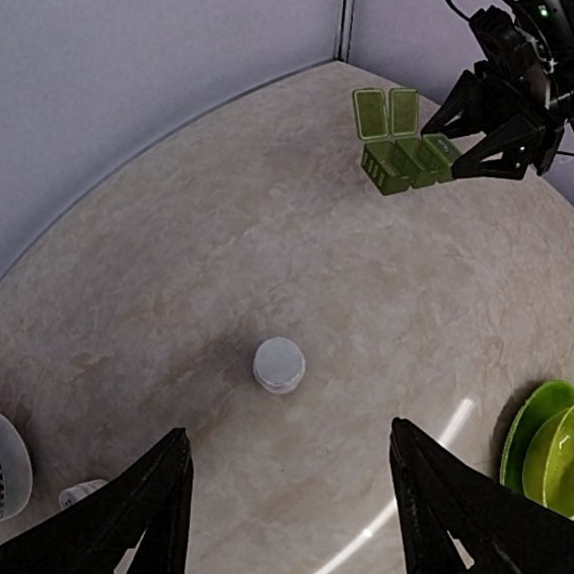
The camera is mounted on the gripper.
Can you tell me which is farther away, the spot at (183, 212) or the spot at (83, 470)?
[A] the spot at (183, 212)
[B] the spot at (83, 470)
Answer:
A
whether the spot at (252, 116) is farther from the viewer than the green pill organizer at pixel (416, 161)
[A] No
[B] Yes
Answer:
B
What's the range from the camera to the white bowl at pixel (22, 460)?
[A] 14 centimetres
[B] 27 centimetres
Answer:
A
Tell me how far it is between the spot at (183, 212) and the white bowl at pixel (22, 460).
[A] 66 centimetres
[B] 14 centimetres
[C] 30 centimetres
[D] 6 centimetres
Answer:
C
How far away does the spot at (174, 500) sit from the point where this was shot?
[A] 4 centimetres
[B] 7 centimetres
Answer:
B
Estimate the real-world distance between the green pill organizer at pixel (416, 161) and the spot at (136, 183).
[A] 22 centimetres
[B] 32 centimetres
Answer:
B
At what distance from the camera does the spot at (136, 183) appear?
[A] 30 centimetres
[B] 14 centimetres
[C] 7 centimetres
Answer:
A
